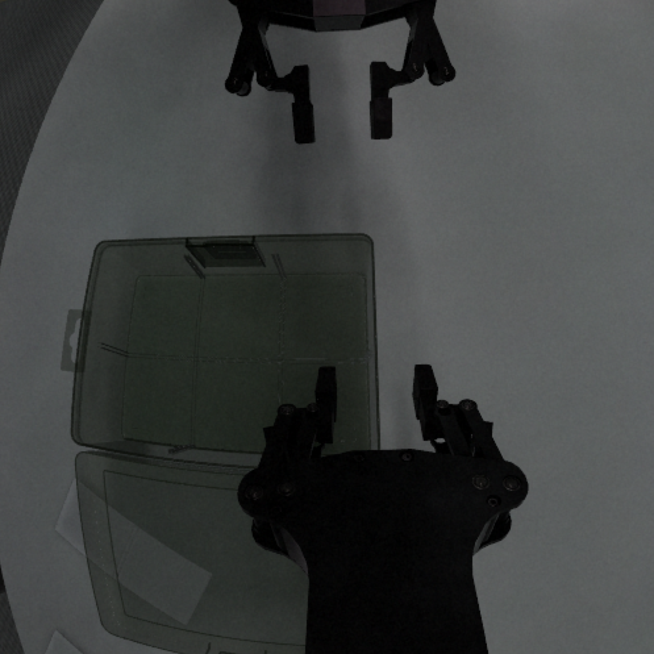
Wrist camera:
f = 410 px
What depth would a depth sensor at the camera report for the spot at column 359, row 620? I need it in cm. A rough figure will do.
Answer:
about 8 cm
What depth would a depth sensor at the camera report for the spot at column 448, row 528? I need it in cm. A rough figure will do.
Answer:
about 10 cm
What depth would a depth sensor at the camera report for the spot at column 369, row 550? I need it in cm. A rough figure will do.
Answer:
about 10 cm
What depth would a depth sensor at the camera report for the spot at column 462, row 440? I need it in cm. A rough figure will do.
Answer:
about 14 cm
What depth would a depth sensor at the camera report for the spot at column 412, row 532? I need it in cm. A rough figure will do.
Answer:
about 10 cm
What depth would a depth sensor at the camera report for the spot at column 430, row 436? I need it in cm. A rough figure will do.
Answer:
about 15 cm
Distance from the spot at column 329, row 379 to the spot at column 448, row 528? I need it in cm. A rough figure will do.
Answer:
about 8 cm
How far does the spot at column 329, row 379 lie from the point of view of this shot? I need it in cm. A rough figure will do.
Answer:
about 17 cm
